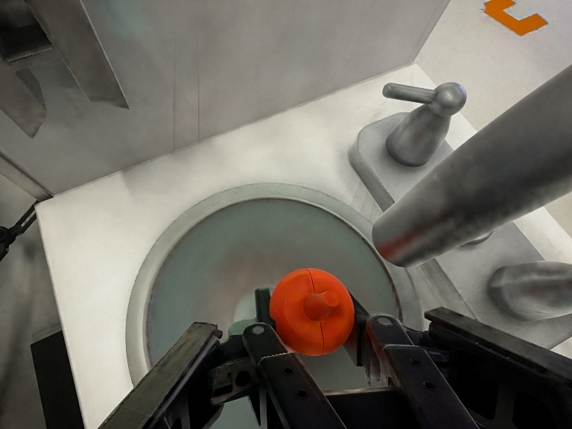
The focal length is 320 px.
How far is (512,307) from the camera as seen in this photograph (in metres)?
0.177

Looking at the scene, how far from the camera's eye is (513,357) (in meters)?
0.100

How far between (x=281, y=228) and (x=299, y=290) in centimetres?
10.6

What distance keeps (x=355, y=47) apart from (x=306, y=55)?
0.039 metres

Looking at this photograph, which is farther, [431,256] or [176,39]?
[176,39]

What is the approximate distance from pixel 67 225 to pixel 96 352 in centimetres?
8.0

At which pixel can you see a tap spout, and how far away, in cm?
[535, 143], 6.2 cm

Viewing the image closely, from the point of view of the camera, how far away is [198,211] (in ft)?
0.641

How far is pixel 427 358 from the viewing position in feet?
0.314

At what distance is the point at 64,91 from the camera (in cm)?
13.6

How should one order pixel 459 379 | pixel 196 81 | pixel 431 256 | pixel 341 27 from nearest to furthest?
1. pixel 431 256
2. pixel 459 379
3. pixel 196 81
4. pixel 341 27

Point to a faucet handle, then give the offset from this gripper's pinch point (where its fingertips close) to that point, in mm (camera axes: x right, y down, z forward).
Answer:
(416,151), offset (70, -83, 32)

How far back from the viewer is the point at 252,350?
10.5 cm

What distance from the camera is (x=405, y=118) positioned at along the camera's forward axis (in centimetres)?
19.7

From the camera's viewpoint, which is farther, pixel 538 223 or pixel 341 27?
pixel 538 223

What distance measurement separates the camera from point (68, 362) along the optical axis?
0.500 meters

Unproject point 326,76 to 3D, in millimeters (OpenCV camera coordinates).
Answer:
(27, -97, 229)

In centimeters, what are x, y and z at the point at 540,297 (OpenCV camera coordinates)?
(11.6, 3.8, 16.3)

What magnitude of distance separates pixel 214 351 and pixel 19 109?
119 millimetres
